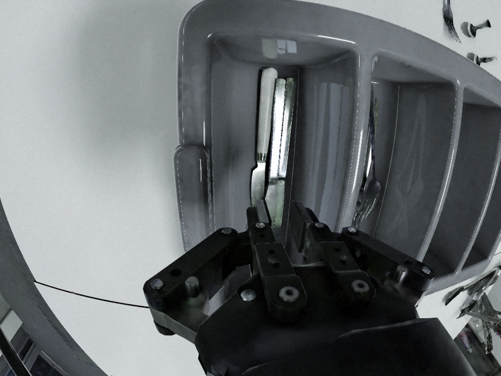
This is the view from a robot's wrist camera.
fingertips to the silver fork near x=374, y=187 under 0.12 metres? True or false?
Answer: false
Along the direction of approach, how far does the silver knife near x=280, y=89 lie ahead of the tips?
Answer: Approx. 9.0 centimetres.
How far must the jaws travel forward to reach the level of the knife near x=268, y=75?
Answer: The knife near x=268, y=75: 9.1 centimetres.
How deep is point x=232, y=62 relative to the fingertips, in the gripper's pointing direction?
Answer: 8.1 centimetres ahead.
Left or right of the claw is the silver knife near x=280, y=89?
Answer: I'd say right.
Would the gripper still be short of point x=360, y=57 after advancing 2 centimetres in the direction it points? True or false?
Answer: false
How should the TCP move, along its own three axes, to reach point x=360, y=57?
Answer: The gripper should go 6.4 centimetres to the right, 12.1 centimetres up and 1.0 centimetres forward.
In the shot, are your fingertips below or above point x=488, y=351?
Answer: The fingertips appear above point x=488, y=351 in the shot.
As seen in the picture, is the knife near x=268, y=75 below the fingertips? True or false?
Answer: False.
